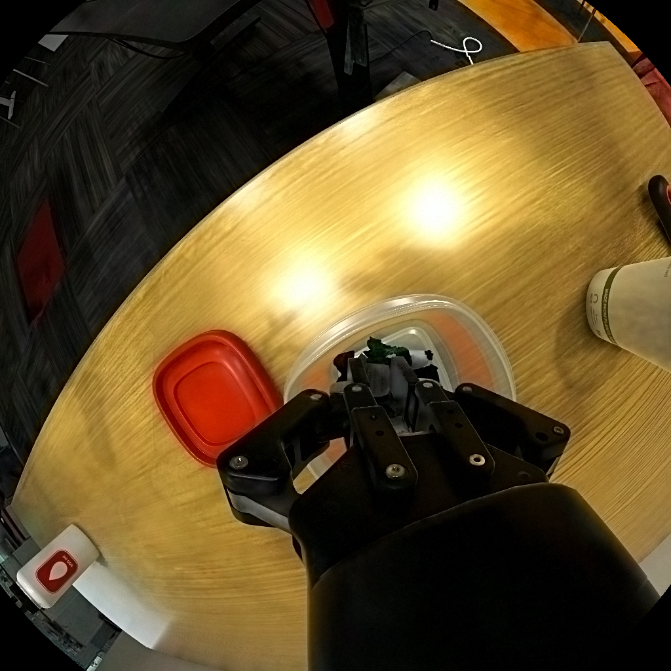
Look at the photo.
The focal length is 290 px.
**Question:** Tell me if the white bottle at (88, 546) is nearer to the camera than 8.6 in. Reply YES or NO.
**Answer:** NO

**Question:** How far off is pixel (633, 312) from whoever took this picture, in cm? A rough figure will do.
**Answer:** 12 cm from the camera.

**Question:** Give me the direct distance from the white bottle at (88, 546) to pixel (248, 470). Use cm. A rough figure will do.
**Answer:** Roughly 66 cm.

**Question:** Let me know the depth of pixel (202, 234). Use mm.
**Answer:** Roughly 204 mm.

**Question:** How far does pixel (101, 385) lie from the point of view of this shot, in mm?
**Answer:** Around 244 mm.

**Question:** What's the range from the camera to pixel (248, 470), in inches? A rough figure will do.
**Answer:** 3 in.

